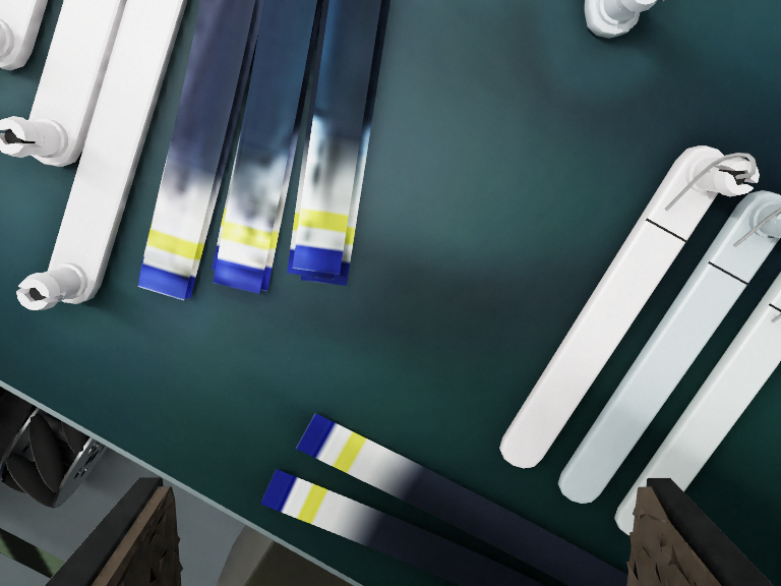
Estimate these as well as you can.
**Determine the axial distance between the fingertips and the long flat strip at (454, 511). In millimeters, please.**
about 75 mm

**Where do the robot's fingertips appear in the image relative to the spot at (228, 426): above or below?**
below

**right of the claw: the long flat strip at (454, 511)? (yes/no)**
yes

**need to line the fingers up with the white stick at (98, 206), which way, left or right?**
left

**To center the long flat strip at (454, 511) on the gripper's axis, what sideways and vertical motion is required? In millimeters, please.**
17 mm right / 41 mm down

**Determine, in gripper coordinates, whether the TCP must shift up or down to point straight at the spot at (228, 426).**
down

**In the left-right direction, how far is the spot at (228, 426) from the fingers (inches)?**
2.0 in left

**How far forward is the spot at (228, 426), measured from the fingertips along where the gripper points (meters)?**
about 0.077 m

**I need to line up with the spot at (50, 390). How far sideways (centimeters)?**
10.4 cm left

